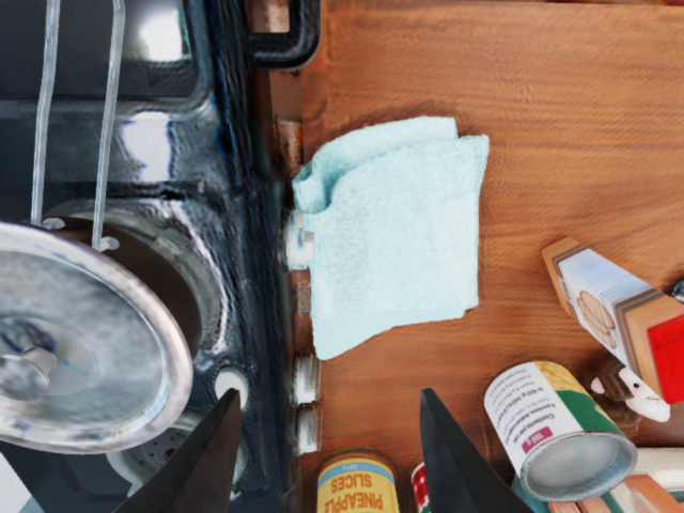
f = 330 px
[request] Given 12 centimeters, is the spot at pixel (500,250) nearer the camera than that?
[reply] No.
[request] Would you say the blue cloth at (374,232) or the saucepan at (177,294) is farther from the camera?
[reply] Probably the blue cloth.
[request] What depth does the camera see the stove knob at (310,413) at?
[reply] It's about 22.3 centimeters away.
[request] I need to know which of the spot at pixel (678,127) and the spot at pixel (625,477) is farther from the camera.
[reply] The spot at pixel (625,477) is more distant.
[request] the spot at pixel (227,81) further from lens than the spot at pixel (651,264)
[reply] No.
